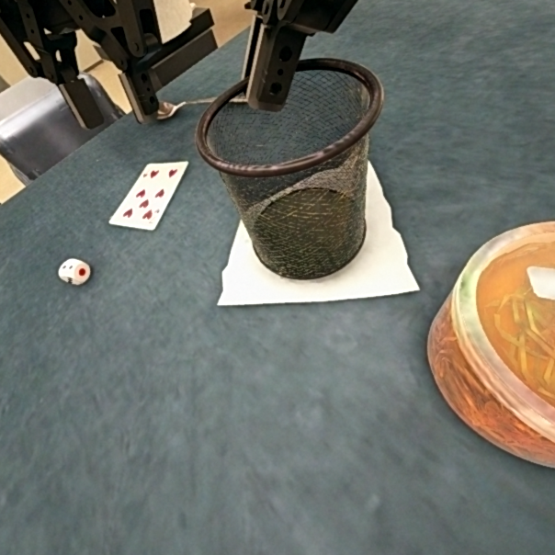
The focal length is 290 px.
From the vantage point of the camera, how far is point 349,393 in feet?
0.541

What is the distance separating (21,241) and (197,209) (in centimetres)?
20.8

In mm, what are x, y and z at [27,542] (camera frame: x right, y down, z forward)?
(-136, 142, 161)

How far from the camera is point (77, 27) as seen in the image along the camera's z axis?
17.7 cm

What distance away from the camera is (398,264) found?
19.1 centimetres

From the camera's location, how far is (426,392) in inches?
6.24

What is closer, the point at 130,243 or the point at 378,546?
the point at 378,546

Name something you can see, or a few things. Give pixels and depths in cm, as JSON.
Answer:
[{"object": "white playing card", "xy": [158, 194], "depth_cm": 27.9}, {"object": "round clear container", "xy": [516, 437], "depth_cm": 11.7}, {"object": "white die", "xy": [79, 268], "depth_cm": 23.6}, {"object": "black mesh cup", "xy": [320, 220], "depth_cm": 14.4}]

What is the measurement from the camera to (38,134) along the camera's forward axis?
43.3 centimetres

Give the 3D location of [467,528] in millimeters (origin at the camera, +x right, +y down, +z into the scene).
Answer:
(76, 101, 134)

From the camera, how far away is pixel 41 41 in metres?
0.184

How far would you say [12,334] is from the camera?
233 millimetres

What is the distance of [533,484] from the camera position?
13.7cm

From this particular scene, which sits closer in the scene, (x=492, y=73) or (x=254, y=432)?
(x=254, y=432)

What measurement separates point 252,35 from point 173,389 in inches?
8.15

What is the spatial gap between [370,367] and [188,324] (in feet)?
0.394

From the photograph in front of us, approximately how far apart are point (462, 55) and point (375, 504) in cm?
38.3

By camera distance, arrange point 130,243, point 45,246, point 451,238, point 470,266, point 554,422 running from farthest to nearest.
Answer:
1. point 45,246
2. point 130,243
3. point 451,238
4. point 470,266
5. point 554,422
